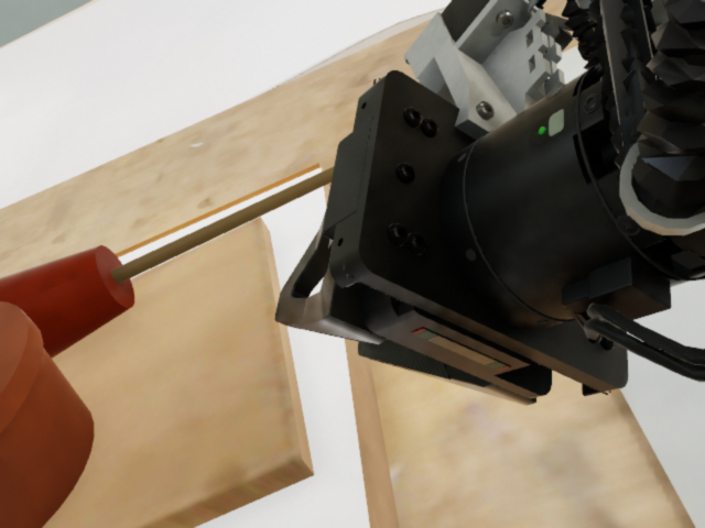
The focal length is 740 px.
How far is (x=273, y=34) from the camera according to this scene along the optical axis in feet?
3.488

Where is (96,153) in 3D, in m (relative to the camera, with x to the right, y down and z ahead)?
(-0.360, -0.155, 1.040)

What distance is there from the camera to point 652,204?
0.289 feet

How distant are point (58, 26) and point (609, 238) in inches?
72.00

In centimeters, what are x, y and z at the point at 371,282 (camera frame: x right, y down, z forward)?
(0.5, 0.4, 18.2)

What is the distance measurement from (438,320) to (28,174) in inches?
41.10

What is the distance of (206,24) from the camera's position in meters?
1.261

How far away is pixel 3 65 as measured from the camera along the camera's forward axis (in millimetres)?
1689

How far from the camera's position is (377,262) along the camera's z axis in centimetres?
18.0

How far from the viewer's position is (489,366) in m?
0.213

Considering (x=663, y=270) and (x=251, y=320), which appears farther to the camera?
(x=251, y=320)

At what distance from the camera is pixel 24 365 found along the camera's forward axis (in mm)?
293

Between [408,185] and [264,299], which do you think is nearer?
[408,185]

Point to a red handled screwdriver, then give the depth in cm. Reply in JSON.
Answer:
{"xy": [82, 283], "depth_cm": 36.5}

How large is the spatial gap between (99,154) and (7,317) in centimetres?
75.8

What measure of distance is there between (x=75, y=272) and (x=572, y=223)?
27.3 cm

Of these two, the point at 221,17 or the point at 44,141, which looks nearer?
the point at 44,141

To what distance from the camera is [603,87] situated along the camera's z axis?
12.2cm
